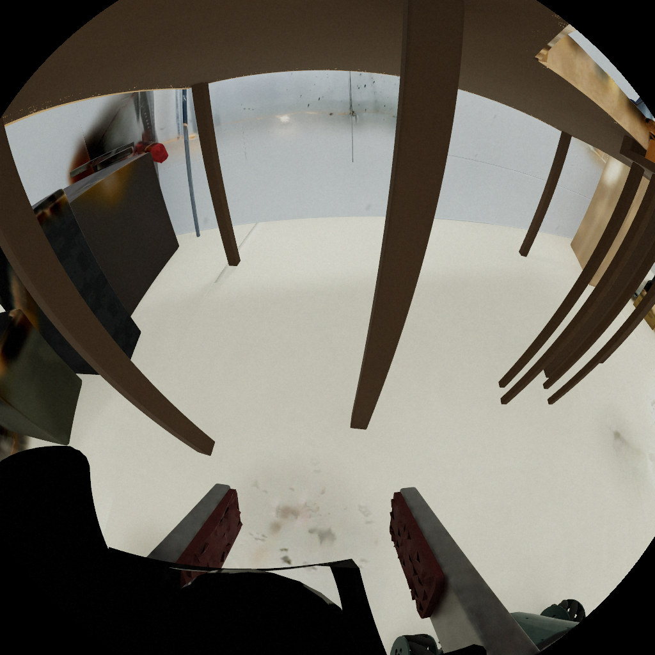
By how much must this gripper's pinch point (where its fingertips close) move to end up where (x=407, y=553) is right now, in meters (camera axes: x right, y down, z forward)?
(0.025, -0.002, -0.022)

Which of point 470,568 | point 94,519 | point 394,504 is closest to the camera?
point 94,519

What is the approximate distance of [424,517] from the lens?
5.4 cm

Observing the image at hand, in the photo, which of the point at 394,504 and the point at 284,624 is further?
the point at 394,504

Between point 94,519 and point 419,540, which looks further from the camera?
point 419,540

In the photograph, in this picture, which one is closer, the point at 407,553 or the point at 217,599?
the point at 217,599

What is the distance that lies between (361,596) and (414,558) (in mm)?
53

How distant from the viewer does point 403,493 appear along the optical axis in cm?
6.9

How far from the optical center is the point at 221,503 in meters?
0.06

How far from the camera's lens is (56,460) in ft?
0.03

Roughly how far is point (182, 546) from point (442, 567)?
0.06 meters

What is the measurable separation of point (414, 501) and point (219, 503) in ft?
0.18

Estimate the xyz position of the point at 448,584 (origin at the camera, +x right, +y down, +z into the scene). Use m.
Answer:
(0.023, 0.049, 0.030)

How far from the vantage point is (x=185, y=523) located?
4.7 centimetres

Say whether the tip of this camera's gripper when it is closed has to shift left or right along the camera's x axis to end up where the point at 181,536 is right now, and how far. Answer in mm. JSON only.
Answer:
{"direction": "left", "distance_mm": 29}

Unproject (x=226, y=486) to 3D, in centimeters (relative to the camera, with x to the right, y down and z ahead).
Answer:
(-3.2, 5.1, 7.1)

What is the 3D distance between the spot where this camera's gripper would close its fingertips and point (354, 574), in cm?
7.4

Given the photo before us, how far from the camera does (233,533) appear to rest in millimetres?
62

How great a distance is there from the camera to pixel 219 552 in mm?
50

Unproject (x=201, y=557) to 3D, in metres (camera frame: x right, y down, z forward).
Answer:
(-0.028, 0.051, 0.039)

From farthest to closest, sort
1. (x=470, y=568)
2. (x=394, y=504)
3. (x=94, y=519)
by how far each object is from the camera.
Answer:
1. (x=394, y=504)
2. (x=470, y=568)
3. (x=94, y=519)

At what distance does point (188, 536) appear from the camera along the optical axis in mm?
43

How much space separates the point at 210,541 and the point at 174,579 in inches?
2.22

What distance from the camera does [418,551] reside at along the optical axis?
43 mm

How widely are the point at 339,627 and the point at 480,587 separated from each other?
0.04m
